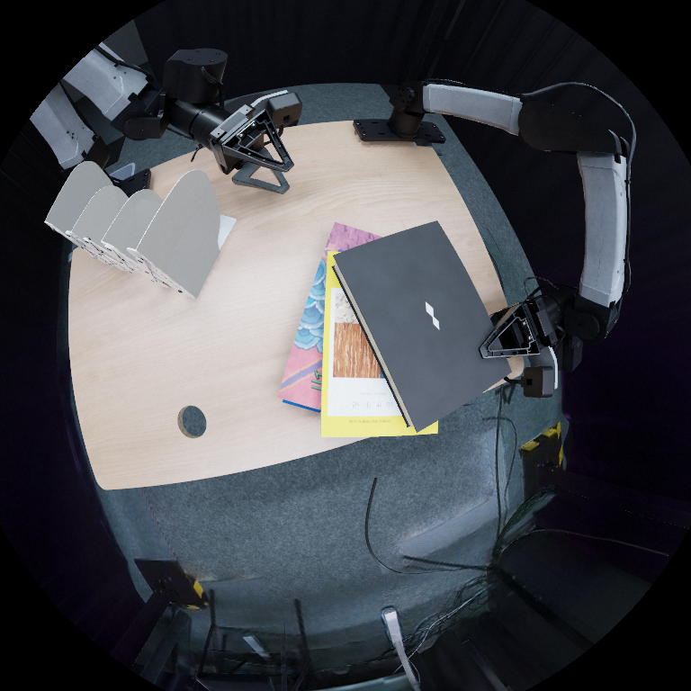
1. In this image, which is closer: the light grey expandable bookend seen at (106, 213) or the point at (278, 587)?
light grey expandable bookend seen at (106, 213)
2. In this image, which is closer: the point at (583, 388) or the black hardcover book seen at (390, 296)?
black hardcover book seen at (390, 296)
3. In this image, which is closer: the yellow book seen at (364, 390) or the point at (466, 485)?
yellow book seen at (364, 390)
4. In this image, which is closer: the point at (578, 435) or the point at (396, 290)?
point at (396, 290)
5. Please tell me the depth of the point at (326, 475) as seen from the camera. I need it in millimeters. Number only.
972
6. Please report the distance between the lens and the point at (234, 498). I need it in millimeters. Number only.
909
